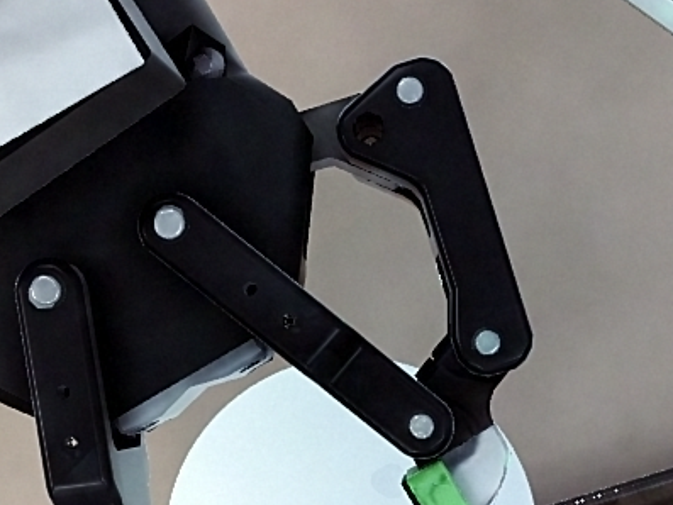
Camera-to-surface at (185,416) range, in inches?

approximately 19.2 in

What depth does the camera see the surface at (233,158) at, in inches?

approximately 8.7 in

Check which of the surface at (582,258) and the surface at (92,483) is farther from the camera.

the surface at (582,258)

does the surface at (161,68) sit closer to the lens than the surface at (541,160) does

yes

